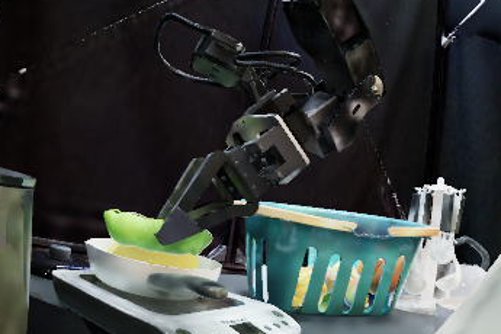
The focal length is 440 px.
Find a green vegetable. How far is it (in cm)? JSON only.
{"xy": [135, 231], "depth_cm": 31.5}
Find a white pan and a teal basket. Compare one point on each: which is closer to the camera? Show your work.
White pan: pixel (154, 280), depth: about 28.9 cm
Teal basket: pixel (285, 240), depth: about 48.3 cm
Compare the depths: 28.9 < 48.3
Closer to the camera: white pan
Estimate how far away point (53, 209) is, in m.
0.561
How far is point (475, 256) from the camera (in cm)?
103.3
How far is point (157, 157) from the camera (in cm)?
67.7
